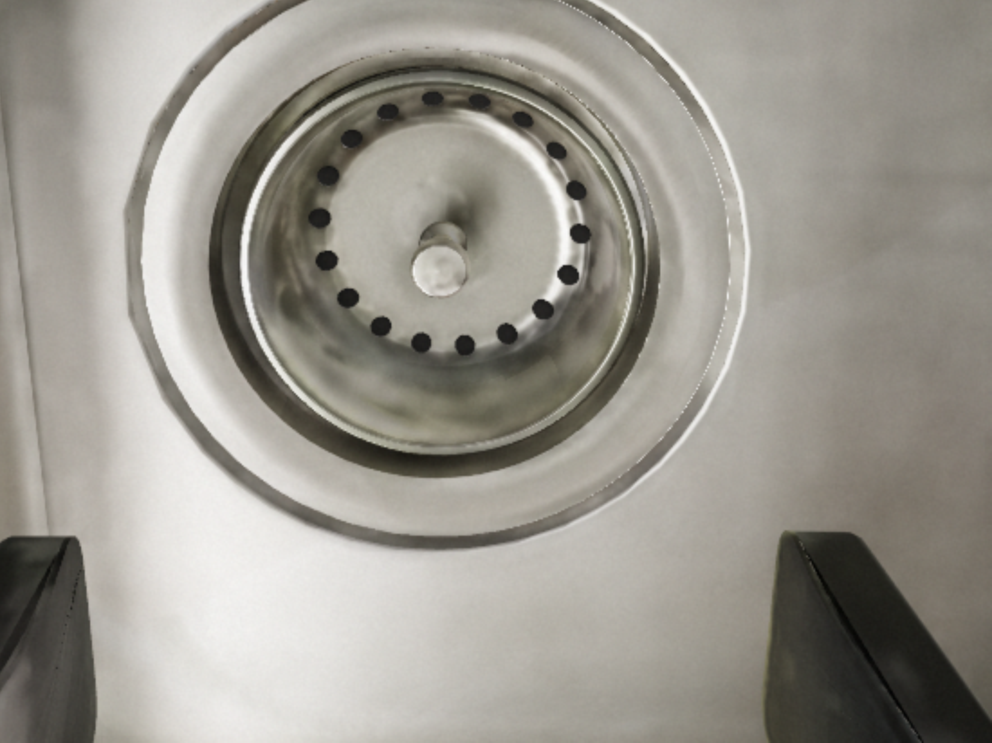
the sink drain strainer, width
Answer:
79 mm
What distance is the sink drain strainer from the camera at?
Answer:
266 mm
